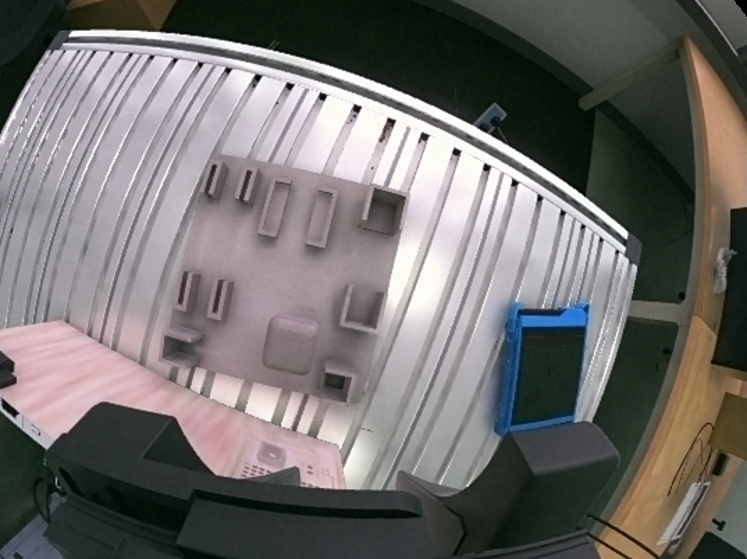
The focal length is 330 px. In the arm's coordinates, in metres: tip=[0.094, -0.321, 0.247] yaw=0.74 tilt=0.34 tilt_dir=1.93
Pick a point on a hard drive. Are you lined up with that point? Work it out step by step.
Hard drive: pixel (544, 334)
Going straight down, the gripper lands at: (330, 378)
Offset right in the picture ≈ 0.231 m
Offset up in the picture ≈ 0.045 m
Picture right, in the arm's axes = (cos(yaw), sin(yaw)) = (cos(0.74), sin(0.74)) = (0.738, 0.674)
Picture up, in the arm's axes = (-sin(yaw), cos(yaw)) = (-0.674, 0.738)
Move = offset right × picture right + offset up × picture up = 0.231 × (0.738, 0.674) + 0.045 × (-0.674, 0.738) = (0.140, 0.189) m
Goal = tip + move = (0.094, -0.321) + (0.140, 0.189) = (0.234, -0.132) m
Length of the move = √(0.140² + 0.189²) = 0.235 m
Lined up (within 0.02 m)? 0.235 ≥ 0.02, so no
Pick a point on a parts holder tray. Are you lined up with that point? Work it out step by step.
Parts holder tray: pixel (278, 308)
Going straight down, the gripper lands at: (330, 378)
Offset right in the picture ≈ -0.051 m
Offset up in the picture ≈ 0.068 m
Picture right, in the arm's axes = (cos(yaw), sin(yaw)) = (cos(0.74), sin(0.74)) = (0.738, 0.674)
Picture up, in the arm's axes = (-sin(yaw), cos(yaw)) = (-0.674, 0.738)
Move = offset right × picture right + offset up × picture up = -0.051 × (0.738, 0.674) + 0.068 × (-0.674, 0.738) = (-0.083, 0.016) m
Goal = tip + move = (0.094, -0.321) + (-0.083, 0.016) = (0.011, -0.305) m
Length of the move = √((-0.083)² + 0.016²) = 0.085 m
Lined up (within 0.02 m)? 0.085 ≥ 0.02, so no
